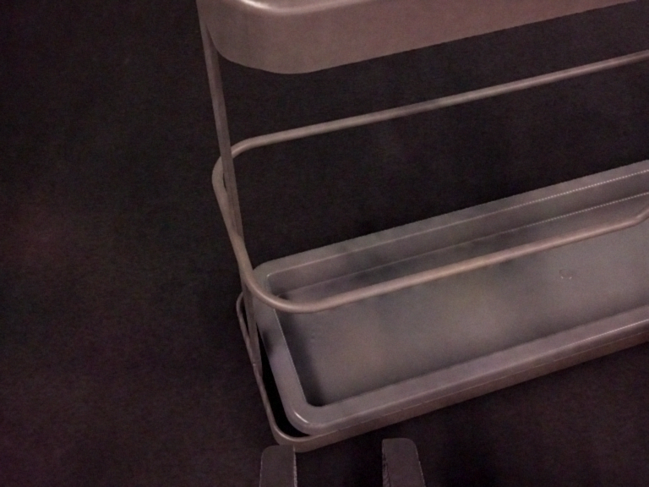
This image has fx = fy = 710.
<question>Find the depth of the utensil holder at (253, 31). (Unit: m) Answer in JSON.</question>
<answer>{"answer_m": 0.109}</answer>
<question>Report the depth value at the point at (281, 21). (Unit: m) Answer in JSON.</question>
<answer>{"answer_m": 0.107}</answer>
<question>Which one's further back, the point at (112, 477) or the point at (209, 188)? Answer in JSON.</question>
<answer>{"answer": "point at (209, 188)"}</answer>
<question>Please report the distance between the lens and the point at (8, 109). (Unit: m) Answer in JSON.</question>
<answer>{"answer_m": 0.336}</answer>
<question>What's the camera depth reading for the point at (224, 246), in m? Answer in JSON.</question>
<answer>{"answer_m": 0.282}</answer>
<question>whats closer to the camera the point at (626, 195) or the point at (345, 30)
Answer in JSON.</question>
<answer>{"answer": "point at (345, 30)"}</answer>
